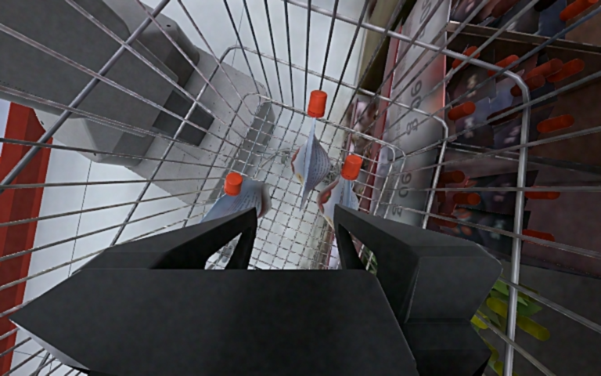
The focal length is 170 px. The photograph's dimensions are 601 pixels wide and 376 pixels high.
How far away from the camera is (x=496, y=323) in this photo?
9.63 inches

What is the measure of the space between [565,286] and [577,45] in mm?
465

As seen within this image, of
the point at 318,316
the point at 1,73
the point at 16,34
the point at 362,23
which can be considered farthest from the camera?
the point at 1,73

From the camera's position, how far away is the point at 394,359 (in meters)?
0.025

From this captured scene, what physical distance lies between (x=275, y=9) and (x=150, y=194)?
3.622 feet

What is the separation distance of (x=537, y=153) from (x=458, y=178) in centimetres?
27.5

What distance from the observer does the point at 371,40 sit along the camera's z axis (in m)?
0.723

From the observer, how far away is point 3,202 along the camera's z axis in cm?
74.6

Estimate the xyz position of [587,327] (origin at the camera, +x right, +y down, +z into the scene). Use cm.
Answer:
(60.6, 29.5, 36.8)

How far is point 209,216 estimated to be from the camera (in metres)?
0.191

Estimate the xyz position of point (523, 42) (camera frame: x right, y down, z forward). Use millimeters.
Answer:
(293, -190, 228)

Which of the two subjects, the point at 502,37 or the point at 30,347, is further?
the point at 30,347

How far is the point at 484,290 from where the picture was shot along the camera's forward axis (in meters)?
0.042

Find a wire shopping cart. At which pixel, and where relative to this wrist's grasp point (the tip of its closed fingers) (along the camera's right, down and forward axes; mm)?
(507, 73), offset (164, -106, 15)

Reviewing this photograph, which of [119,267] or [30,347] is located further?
[30,347]

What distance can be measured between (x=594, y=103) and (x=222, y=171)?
2.639ft

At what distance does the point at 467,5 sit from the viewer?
0.270 m

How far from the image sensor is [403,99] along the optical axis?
32.7 centimetres
